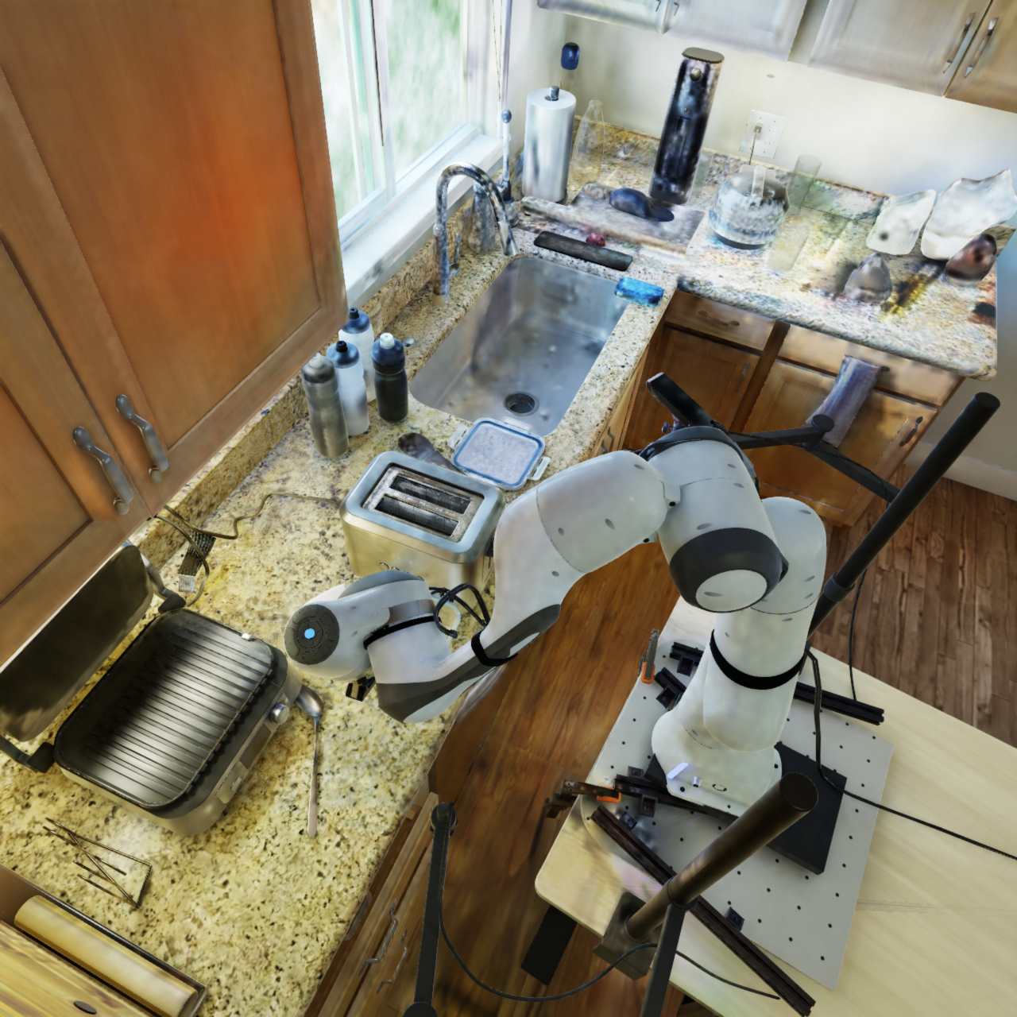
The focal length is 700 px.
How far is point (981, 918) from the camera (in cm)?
113.5
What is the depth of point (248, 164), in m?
0.764
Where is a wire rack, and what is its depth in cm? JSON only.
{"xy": [67, 830], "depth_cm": 94.7}
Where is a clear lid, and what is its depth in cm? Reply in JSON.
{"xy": [480, 458], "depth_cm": 157.0}
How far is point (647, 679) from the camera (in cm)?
134.3
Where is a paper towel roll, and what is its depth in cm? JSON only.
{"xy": [551, 168], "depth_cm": 216.0}
